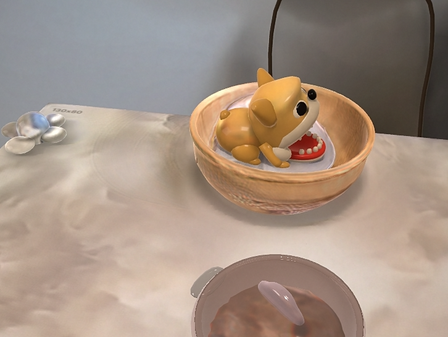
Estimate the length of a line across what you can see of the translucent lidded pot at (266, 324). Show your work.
Real span ≈ 15.1 cm
Opposite edges: (195, 324), (363, 324)
Apparent span = 363 − 195 = 168 px
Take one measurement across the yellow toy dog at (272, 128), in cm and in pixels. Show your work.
Real span ≈ 11.1 cm
Opposite edges: (265, 157), (285, 77)
Apparent span = √((285 − 265)² + (157 − 77)²) = 82 px
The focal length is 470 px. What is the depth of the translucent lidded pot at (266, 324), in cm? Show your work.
Depth = focal length × real span / apparent span = 470 × 15.1 / 168 = 42.2 cm
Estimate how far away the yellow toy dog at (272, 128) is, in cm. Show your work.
Depth = focal length × real span / apparent span = 470 × 11.1 / 82 = 63.6 cm
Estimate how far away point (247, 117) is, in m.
0.647
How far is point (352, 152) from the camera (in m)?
0.698
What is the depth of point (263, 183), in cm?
56.3
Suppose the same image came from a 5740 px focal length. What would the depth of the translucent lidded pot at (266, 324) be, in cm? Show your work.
Depth = focal length × real span / apparent span = 5740 × 15.1 / 168 = 515.9 cm
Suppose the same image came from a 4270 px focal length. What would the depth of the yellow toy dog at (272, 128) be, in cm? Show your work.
Depth = focal length × real span / apparent span = 4270 × 11.1 / 82 = 578.0 cm
